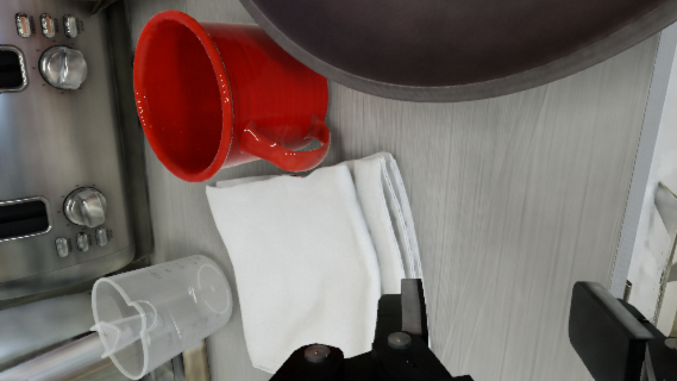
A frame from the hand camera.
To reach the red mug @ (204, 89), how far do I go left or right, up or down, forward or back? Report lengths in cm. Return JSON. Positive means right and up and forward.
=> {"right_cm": -15.6, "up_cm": 6.2, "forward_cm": 18.4}
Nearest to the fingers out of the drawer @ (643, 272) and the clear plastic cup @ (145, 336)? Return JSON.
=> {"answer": "clear plastic cup"}
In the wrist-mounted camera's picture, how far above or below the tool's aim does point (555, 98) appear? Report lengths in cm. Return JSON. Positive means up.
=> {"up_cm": 6.2}
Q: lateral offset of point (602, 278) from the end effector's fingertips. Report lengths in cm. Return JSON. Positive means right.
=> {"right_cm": 6.5}
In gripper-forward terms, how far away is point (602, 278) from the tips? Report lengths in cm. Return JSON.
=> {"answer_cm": 6.9}
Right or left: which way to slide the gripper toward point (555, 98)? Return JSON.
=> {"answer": "right"}
